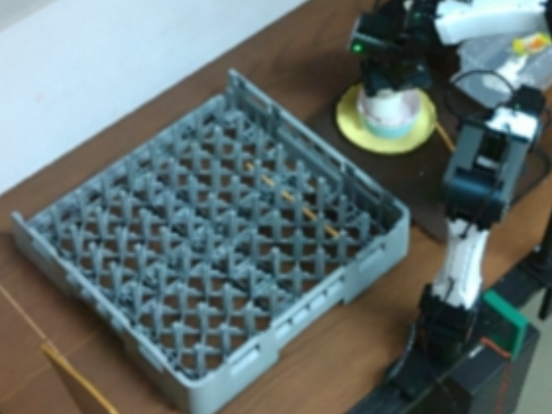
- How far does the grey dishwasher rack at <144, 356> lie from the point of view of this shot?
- Approx. 1.83 m
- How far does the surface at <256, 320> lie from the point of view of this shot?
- Approx. 1.94 m
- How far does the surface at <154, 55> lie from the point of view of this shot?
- Approx. 2.17 m
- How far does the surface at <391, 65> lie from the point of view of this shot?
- Approx. 1.96 m
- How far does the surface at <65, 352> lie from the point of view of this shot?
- Approx. 1.91 m
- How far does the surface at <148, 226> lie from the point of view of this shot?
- Approx. 2.00 m
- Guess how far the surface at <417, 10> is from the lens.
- Approx. 1.87 m
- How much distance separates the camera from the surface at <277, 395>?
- Approx. 1.85 m
